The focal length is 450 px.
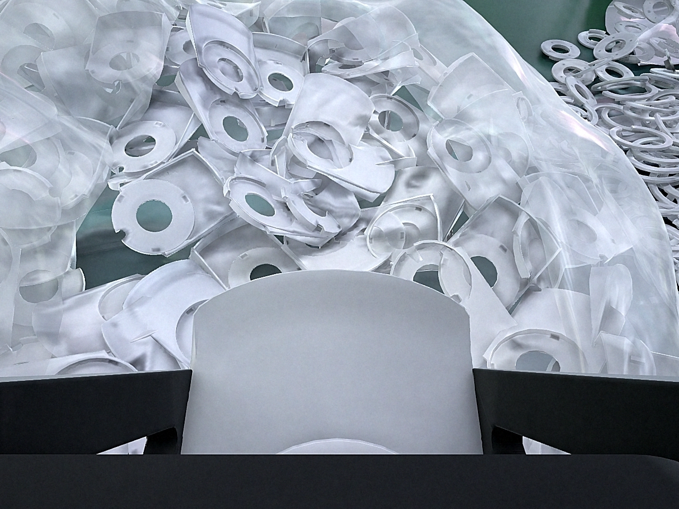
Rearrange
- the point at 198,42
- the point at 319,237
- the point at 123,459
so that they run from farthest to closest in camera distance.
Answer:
the point at 198,42 > the point at 319,237 > the point at 123,459

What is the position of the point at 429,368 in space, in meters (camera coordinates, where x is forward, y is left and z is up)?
(0.094, -0.019, -0.023)

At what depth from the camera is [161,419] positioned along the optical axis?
0.251ft

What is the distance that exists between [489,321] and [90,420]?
0.856ft

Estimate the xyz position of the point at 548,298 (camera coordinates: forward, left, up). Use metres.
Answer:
(0.290, -0.133, -0.028)

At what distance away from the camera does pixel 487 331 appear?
284mm

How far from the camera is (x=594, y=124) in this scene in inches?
17.65

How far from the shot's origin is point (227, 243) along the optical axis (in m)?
0.345

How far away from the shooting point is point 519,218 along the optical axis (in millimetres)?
300

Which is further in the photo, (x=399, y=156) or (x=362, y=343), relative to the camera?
(x=399, y=156)

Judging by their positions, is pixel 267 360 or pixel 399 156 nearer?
pixel 267 360

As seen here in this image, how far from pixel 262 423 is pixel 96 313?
0.238 m

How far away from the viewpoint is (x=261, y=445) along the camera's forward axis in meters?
0.085

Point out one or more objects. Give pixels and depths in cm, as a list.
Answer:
- ring (648, 86): 46.9 cm
- loose housing (227, 44): 37.5 cm
- flanged disc (575, 64): 51.5 cm

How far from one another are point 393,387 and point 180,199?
0.903ft

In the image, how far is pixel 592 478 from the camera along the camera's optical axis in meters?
0.018

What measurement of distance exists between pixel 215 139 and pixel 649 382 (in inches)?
13.16

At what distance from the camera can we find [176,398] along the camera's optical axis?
83 mm
